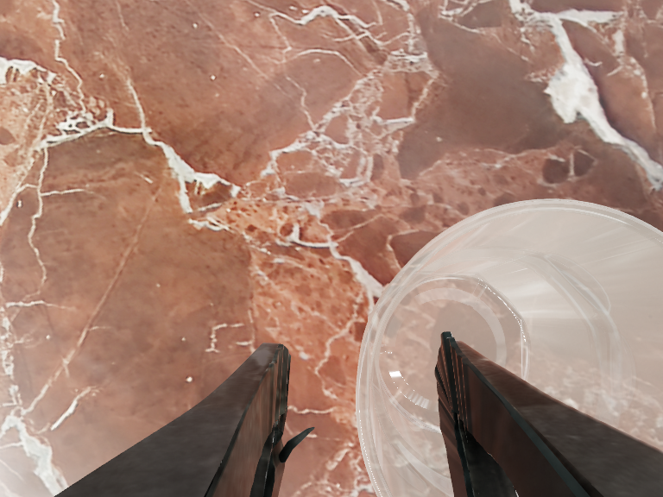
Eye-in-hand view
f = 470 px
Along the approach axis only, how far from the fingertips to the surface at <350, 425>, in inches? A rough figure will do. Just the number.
2
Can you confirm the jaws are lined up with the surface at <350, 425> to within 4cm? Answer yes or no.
No
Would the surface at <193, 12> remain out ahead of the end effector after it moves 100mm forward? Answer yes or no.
Yes
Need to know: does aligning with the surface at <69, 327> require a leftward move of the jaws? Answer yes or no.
Yes
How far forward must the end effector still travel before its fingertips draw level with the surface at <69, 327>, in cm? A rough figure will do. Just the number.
7
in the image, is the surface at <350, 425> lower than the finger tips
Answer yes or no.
Yes
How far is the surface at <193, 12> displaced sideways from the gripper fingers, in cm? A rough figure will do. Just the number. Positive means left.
6
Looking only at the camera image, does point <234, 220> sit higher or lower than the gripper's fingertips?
Higher
